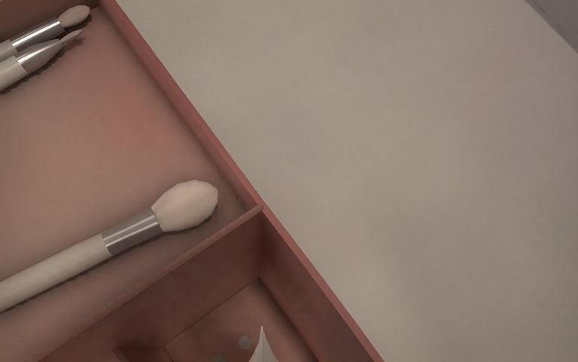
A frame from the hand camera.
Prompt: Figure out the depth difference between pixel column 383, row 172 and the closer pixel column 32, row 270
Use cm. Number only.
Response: 12.4

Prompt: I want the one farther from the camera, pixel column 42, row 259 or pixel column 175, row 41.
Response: pixel column 175, row 41

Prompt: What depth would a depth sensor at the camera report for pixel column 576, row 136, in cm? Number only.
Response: 26.8

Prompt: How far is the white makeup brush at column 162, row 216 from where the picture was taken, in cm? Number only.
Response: 13.6

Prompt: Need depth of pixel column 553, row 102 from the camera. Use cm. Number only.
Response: 27.5

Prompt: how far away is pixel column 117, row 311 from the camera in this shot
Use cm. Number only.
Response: 11.7

